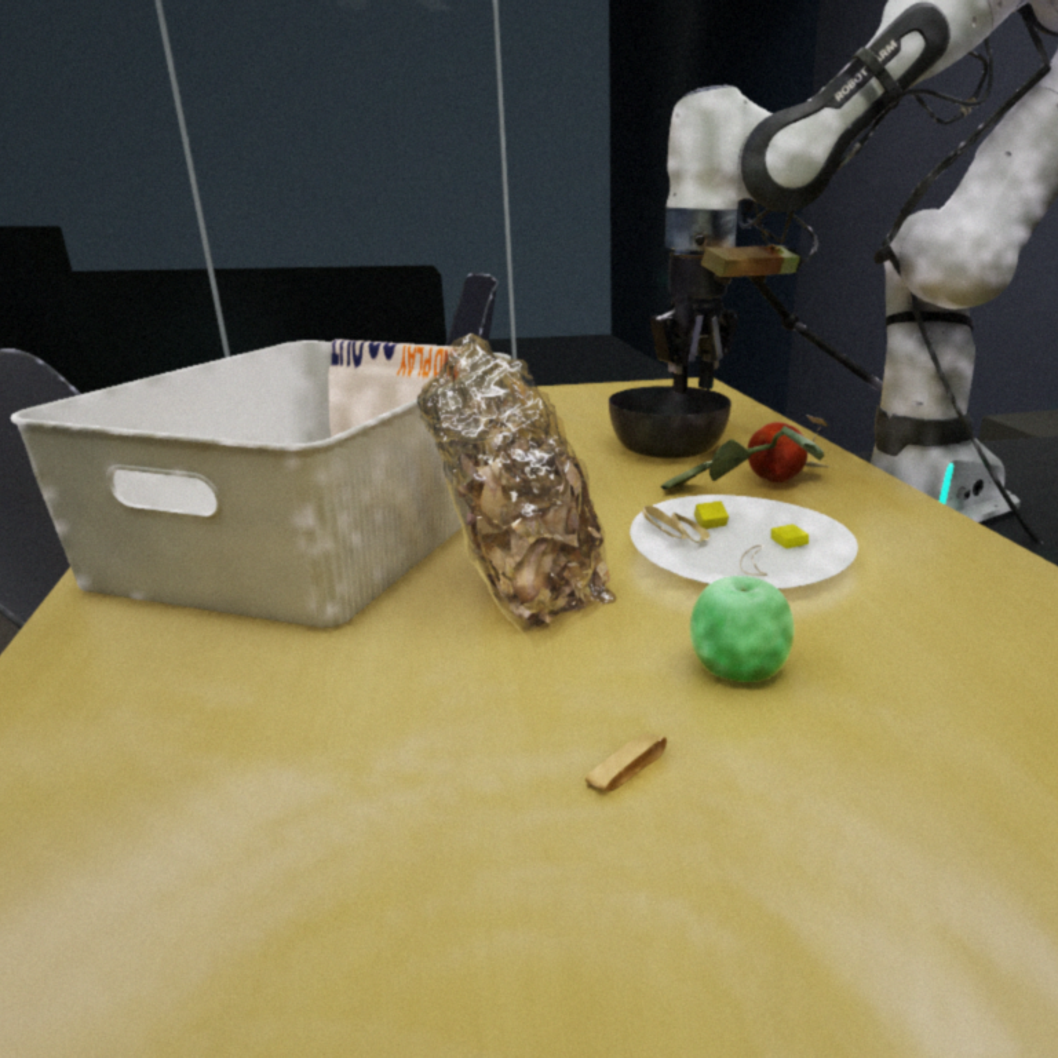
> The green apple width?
about 77 millimetres
